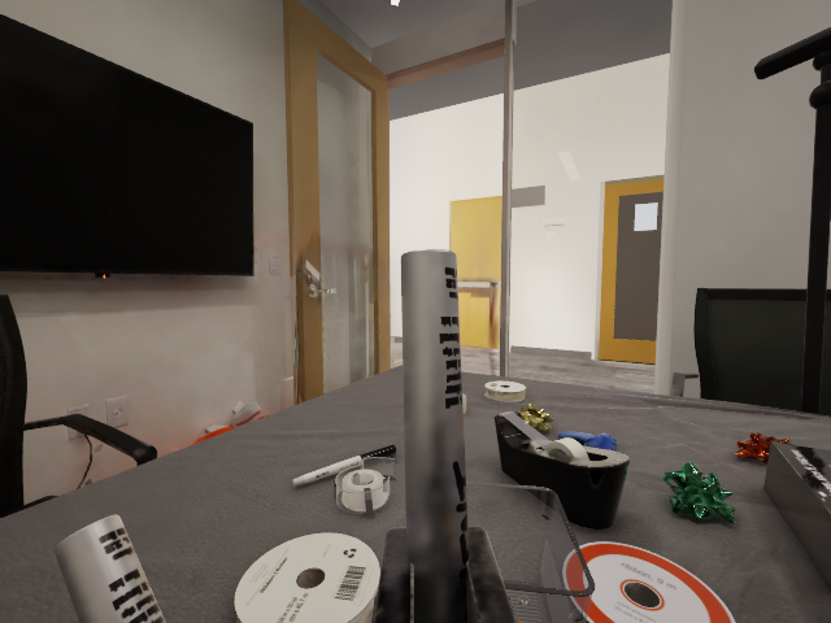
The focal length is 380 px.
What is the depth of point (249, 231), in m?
1.841
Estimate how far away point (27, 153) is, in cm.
114.6
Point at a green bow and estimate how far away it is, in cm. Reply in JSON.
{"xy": [704, 499], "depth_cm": 37.1}
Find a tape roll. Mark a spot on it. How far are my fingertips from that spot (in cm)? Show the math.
Where the fingertips would meet: pixel (436, 571), depth ≈ 9.2 cm
Tape roll: pixel (369, 489), depth ≈ 38.8 cm
Ahead = object depth - fingertip depth = 38.8 - 9.2 = 29.6 cm
Right of the fingertips ≈ -5.2 cm
Down from the fingertips ≈ 12.0 cm
Distance = √(ahead² + right² + down²) = √(29.6² + (-5.2)² + 12.0²) = 32.4 cm
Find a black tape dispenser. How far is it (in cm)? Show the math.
Location: (529, 460)
Opposite edges: (498, 449), (620, 497)
Size in the image = √((620 - 498)² + (497 - 449)²) = 131 px
Physical size ≈ 14.1 cm
Distance = focal length · physical size / size in the image = 380 · 14.1 / 131 = 40.9 cm
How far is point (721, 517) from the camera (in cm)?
37.3
